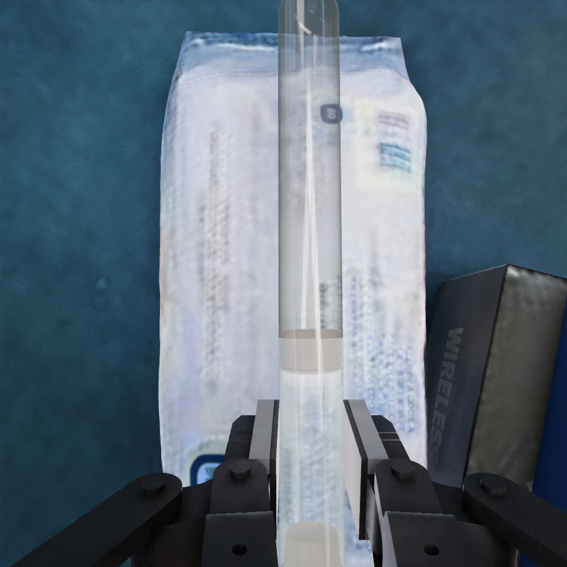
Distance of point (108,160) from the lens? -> 26 centimeters.
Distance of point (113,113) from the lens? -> 26 centimeters.
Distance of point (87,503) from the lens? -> 25 centimeters.
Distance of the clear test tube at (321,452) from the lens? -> 14 centimeters.
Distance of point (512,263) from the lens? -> 26 centimeters.
